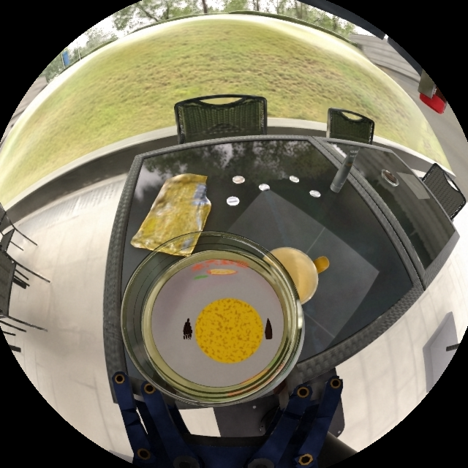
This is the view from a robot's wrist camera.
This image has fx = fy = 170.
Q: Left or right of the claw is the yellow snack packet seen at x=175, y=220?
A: left
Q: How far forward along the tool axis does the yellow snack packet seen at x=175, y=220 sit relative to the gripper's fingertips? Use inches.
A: 10.9
